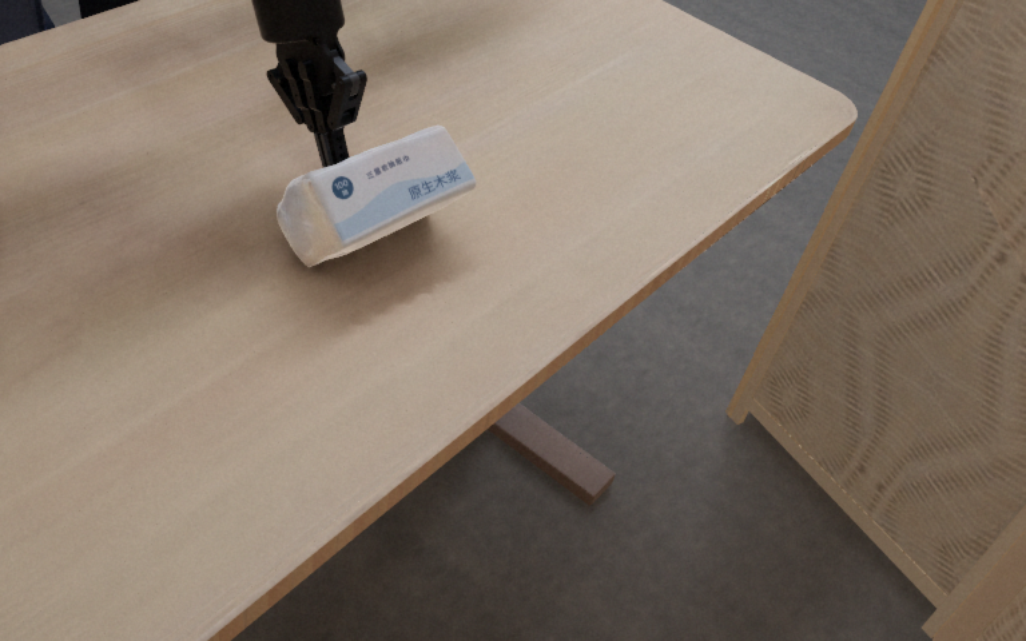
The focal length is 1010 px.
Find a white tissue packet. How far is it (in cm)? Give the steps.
Pixel: (337, 218)
Edge pixels: (283, 233), (460, 152)
Apparent size = sqrt((460 - 283)^2 + (233 - 152)^2) = 195 px
Physical size: about 17.5 cm
Distance from the camera = focal length * physical size / apparent size = 1010 * 17.5 / 195 = 90.6 cm
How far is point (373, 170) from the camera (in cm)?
87.0
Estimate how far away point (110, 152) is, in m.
0.988
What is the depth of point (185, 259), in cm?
90.3
